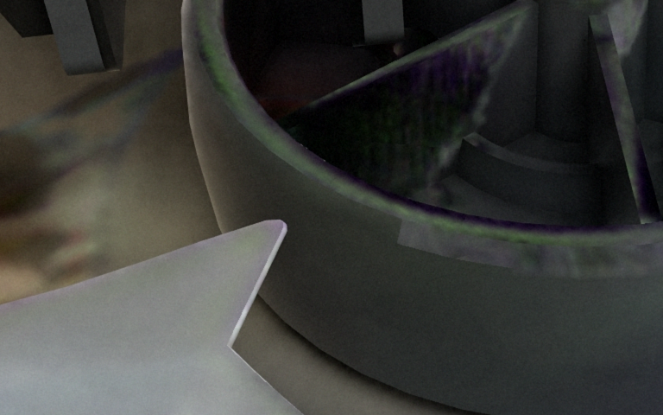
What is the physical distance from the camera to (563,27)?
0.234 m

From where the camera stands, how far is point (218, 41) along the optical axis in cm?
23.2

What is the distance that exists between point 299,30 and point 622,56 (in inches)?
2.10

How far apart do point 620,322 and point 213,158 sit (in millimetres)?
57

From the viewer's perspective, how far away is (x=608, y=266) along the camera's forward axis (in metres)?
0.200

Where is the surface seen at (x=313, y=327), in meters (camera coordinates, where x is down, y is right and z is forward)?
(0.015, -0.002, 0.229)

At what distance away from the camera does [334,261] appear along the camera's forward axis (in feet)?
0.706

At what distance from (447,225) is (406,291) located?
0.011m

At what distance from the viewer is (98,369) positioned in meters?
0.176

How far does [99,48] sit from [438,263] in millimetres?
54

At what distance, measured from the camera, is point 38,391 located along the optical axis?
17.5cm

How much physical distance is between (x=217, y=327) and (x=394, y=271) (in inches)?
1.40

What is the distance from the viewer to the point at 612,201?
22.5 centimetres

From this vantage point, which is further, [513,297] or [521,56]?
[521,56]

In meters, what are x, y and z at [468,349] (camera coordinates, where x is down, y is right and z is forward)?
(0.017, 0.016, 0.213)

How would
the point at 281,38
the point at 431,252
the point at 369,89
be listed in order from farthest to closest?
the point at 281,38 > the point at 369,89 > the point at 431,252

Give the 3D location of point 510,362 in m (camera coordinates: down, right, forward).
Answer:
(0.018, 0.021, 0.212)

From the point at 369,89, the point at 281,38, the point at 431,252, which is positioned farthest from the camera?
the point at 281,38

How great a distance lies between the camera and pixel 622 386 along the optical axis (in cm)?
21.3

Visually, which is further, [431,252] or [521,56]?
[521,56]

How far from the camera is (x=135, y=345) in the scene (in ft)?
0.585
